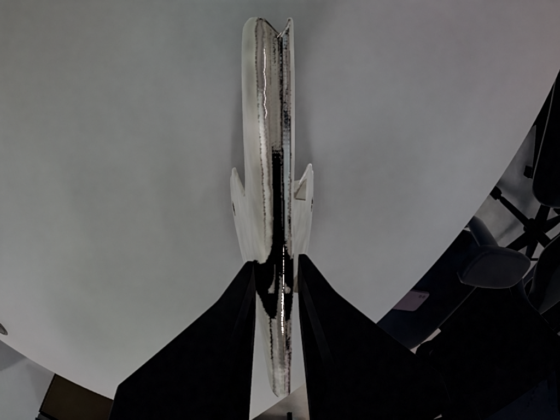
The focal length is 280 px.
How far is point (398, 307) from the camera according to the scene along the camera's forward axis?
651mm

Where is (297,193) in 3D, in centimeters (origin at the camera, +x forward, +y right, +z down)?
(11.2, 0.7, -0.6)

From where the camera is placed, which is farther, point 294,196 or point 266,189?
point 294,196

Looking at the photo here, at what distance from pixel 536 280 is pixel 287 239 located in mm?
1155

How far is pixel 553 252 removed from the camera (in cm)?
62.8

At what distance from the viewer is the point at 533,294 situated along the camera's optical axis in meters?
0.767

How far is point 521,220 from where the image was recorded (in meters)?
0.928

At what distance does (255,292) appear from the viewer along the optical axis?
111mm

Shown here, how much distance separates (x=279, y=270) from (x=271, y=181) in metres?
0.030

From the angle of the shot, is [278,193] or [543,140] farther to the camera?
[543,140]

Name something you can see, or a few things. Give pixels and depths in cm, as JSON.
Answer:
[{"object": "silver metal clip", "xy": [268, 207], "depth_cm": 7.6}]

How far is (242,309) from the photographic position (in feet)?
0.257

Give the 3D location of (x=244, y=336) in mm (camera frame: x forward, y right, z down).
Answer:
(96, -13, 46)

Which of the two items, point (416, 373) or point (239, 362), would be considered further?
point (239, 362)

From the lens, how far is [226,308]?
7.4 cm

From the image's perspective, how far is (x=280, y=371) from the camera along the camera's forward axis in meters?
0.121

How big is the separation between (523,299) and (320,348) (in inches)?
29.83
